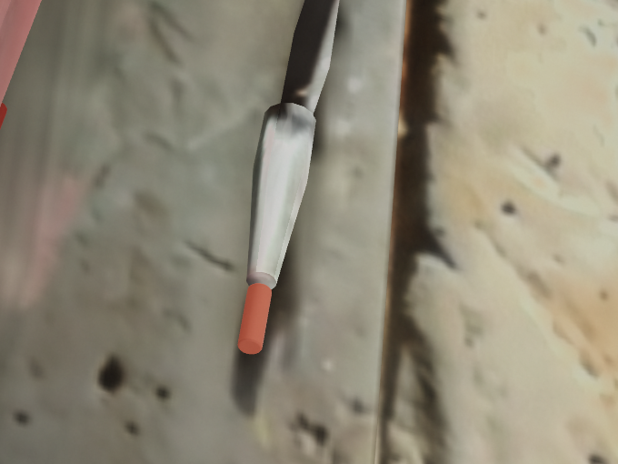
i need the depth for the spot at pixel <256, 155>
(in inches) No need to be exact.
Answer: 47 inches
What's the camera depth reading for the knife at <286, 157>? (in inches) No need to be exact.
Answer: 46 inches
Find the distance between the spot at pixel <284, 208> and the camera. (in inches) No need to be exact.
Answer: 46 inches
